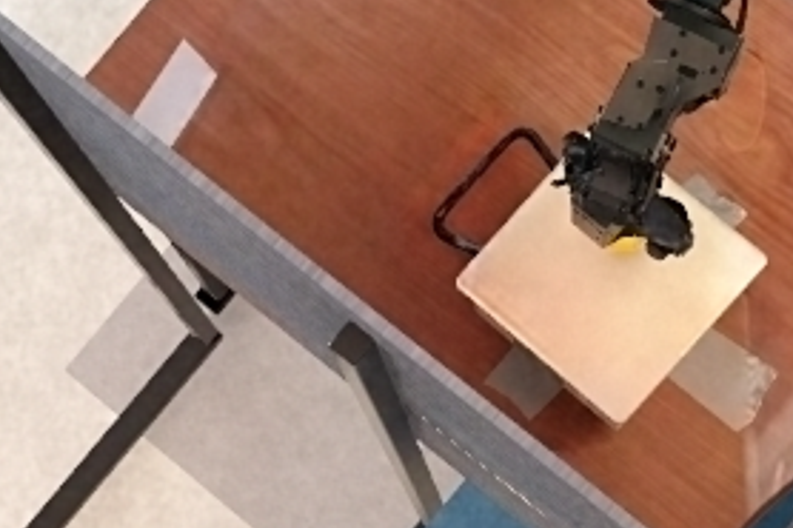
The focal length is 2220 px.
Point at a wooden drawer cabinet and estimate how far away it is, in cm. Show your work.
Pixel: (603, 303)
Edges: (465, 296), (738, 296)
Size in the image = 738 − 465 = 273 px
True size ≈ 17.5 cm
Depth = focal length × true size ÷ size in the image = 2220 × 17.5 ÷ 273 = 142.3 cm
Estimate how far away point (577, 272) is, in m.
1.446
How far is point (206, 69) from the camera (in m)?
1.610
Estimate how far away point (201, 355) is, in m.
2.224
